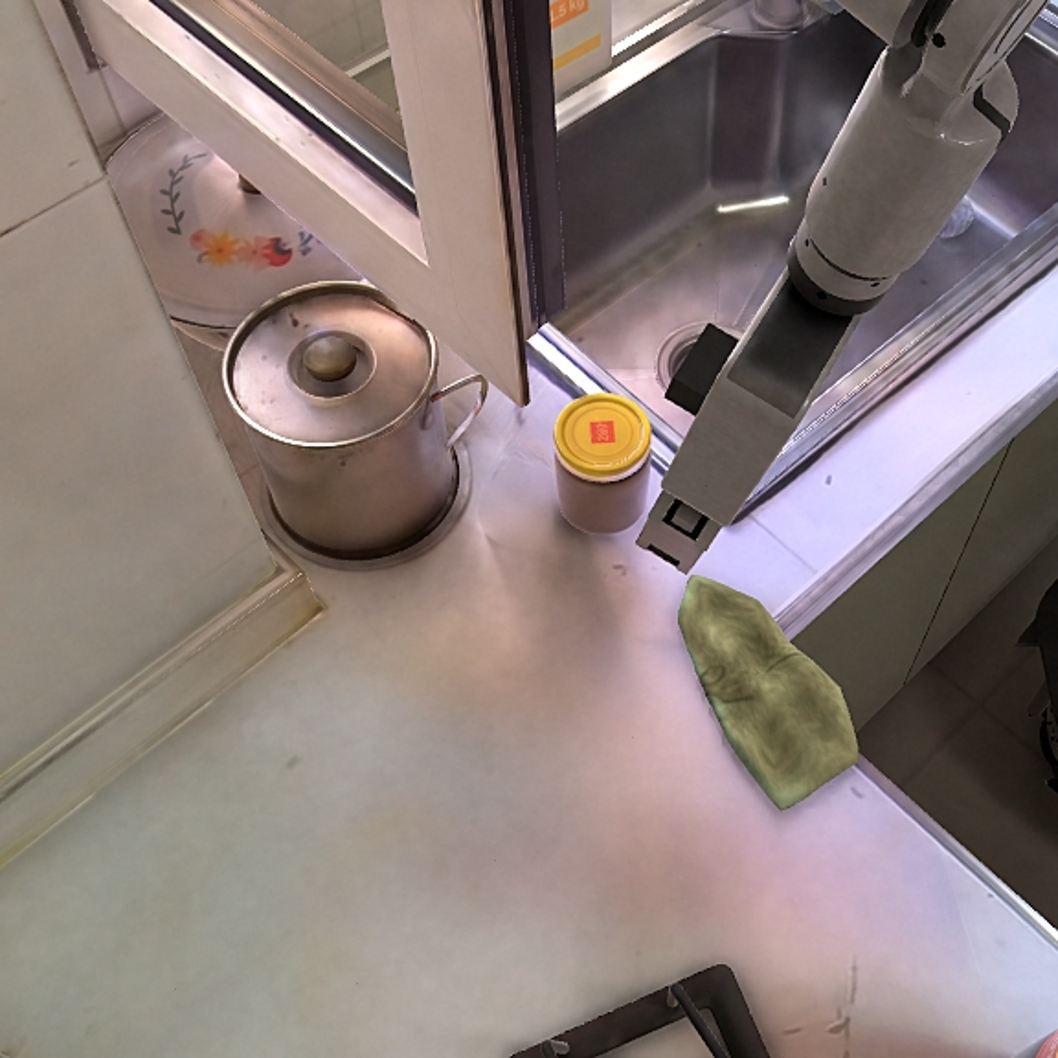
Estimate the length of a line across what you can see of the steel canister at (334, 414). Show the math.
True size ≈ 19.1 cm
Edge pixels: (235, 331), (449, 510)
Size in the image = √((449 - 235)² + (510 - 331)²) = 279 px
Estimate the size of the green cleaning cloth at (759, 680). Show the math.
True size ≈ 17.2 cm
Edge pixels: (689, 579), (829, 780)
Size in the image = √((829 - 689)² + (780 - 579)²) = 245 px
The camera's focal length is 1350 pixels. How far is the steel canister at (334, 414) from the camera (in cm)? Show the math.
Distance from the camera = focal length · true size / size in the image = 1350 · 19.1 / 279 = 92.4 cm
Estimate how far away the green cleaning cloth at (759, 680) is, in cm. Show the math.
Distance from the camera = focal length · true size / size in the image = 1350 · 17.2 / 245 = 94.8 cm
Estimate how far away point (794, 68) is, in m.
1.305
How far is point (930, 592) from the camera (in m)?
1.412
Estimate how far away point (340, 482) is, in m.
0.865
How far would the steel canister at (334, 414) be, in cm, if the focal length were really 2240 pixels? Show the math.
Distance from the camera = focal length · true size / size in the image = 2240 · 19.1 / 279 = 153.3 cm
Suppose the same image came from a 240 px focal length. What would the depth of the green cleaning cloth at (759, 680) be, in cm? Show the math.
Distance from the camera = focal length · true size / size in the image = 240 · 17.2 / 245 = 16.8 cm
